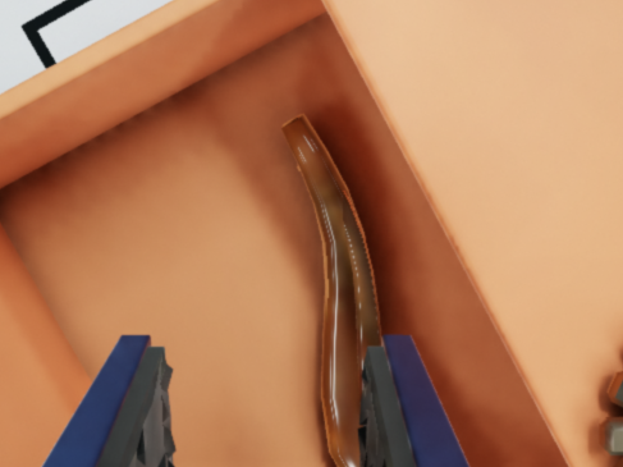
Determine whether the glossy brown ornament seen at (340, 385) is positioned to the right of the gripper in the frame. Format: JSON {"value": true}
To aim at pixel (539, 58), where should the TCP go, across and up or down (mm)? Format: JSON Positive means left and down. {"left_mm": -44, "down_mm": -44}
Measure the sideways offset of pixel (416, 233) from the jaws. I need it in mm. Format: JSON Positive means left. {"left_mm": -37}
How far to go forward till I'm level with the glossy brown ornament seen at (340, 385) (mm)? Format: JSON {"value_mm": 69}
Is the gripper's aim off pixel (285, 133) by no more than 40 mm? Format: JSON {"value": true}
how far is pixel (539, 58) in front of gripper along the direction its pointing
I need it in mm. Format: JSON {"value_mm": 36}
